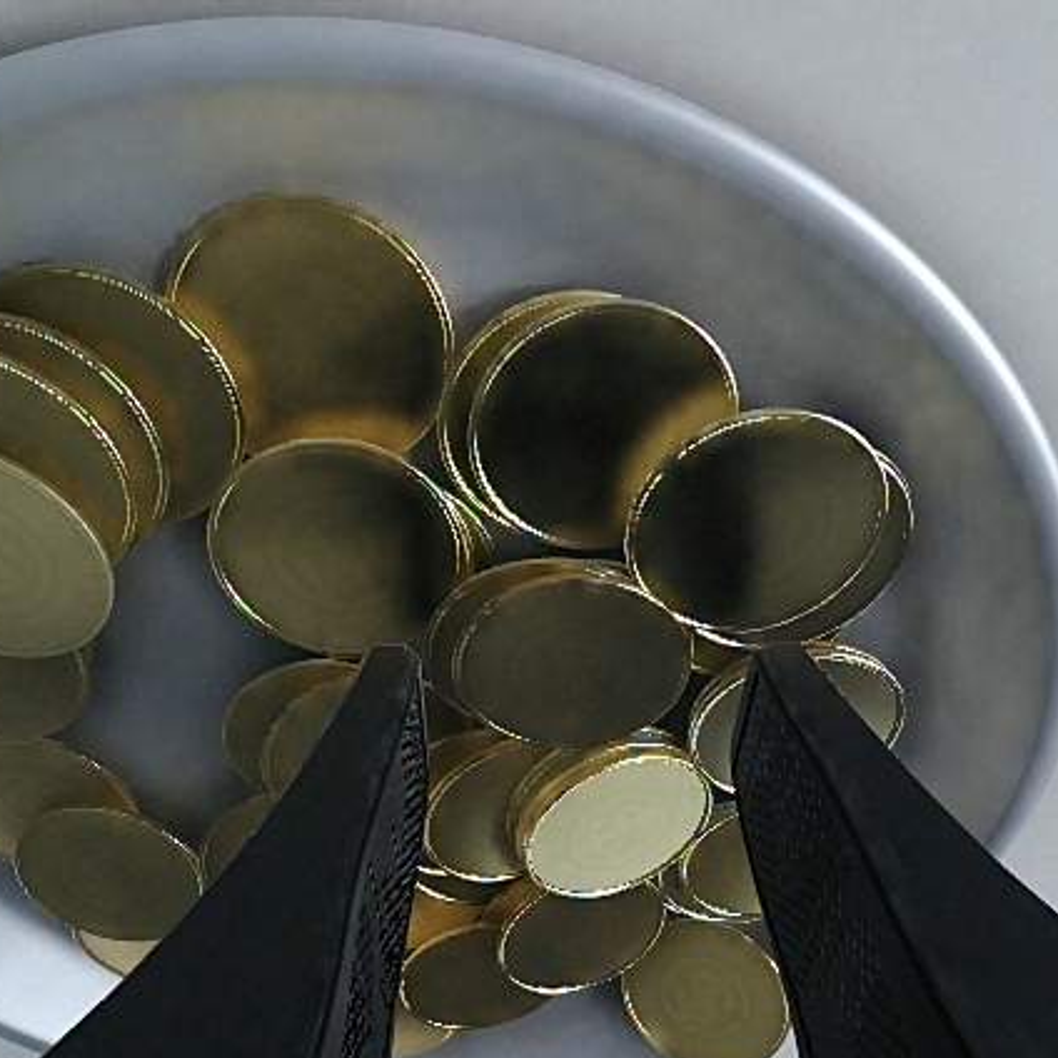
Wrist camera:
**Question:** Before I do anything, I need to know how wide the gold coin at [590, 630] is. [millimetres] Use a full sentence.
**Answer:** The breadth of the gold coin at [590, 630] is about 33 millimetres.

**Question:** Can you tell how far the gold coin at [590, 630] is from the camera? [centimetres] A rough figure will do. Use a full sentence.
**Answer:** The range from the camera to the gold coin at [590, 630] is 12 centimetres.

